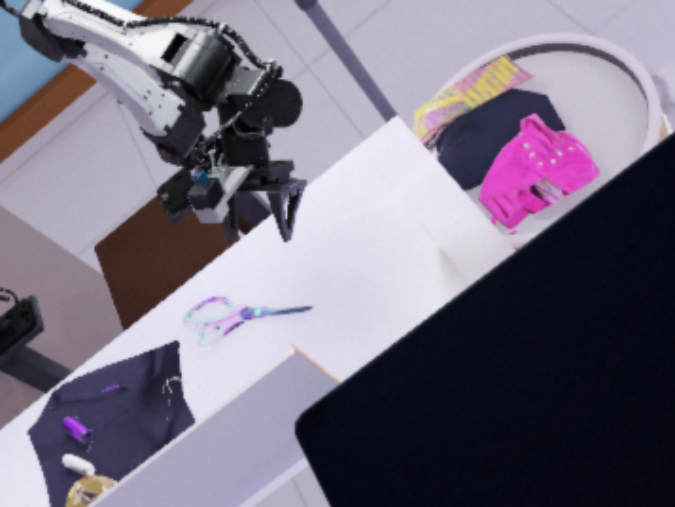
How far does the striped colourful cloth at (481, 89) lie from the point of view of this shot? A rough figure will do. Roughly 1.4 meters.
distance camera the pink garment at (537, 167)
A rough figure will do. Roughly 1.3 meters.
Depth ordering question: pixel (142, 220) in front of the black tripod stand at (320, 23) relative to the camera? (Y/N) N.
